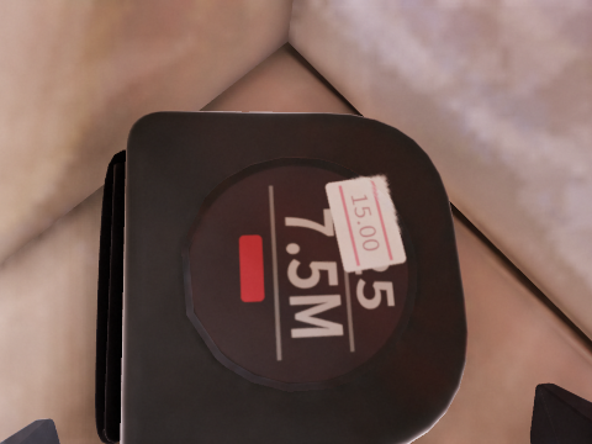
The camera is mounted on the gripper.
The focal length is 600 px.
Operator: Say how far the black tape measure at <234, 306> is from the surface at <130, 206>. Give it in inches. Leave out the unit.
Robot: 1.3
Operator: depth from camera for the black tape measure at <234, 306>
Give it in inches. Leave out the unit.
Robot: 5.2
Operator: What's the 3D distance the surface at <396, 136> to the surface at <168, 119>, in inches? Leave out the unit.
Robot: 2.2
